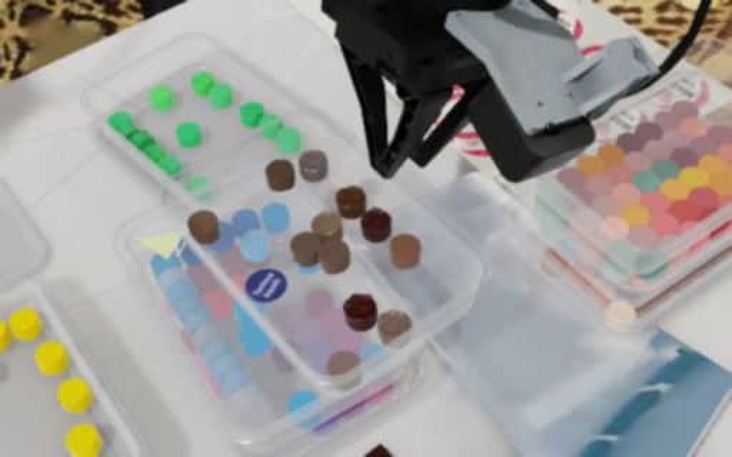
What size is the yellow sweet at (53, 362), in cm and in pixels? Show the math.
Physical size ≈ 2.1 cm
Edges: (44, 343), (59, 374)
Size in the image = √((59 − 44)² + (374 − 343)²) = 34 px
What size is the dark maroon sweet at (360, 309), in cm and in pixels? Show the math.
Physical size ≈ 1.9 cm
Edges: (360, 294), (360, 330)
Size in the image = 330 − 294 = 36 px
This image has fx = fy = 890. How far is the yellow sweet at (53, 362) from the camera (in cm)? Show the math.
Depth = focal length × physical size / size in the image = 890 × 2.1 / 34 = 55.0 cm
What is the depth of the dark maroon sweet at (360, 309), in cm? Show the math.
Depth = focal length × physical size / size in the image = 890 × 1.9 / 36 = 47.0 cm
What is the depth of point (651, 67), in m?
0.375
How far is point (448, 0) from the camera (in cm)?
39.4
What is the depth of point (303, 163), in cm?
53.8
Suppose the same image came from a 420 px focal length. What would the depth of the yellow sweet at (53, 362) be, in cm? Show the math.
Depth = focal length × physical size / size in the image = 420 × 2.1 / 34 = 25.9 cm
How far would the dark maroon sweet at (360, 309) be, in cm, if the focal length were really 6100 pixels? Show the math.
Depth = focal length × physical size / size in the image = 6100 × 1.9 / 36 = 321.9 cm
